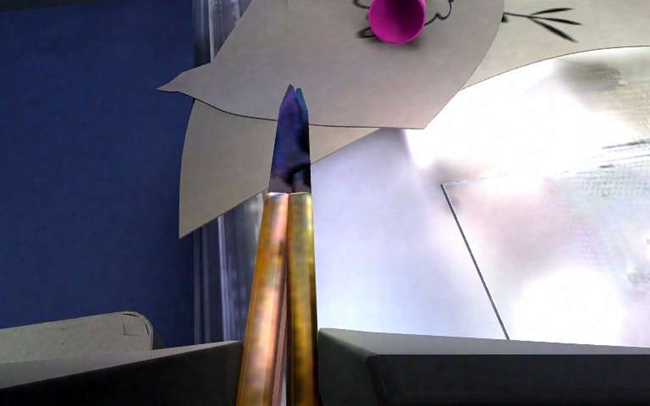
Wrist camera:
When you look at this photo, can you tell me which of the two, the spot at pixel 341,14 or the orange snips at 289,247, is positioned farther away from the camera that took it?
The spot at pixel 341,14.
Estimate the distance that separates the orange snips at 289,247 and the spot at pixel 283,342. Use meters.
0.021 m.
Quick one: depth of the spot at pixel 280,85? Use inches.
11.9 in.
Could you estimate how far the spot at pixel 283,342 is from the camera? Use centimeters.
10.0 cm.
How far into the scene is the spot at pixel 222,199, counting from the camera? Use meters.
0.247 m.
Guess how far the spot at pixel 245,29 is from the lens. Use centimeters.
34.3 cm.
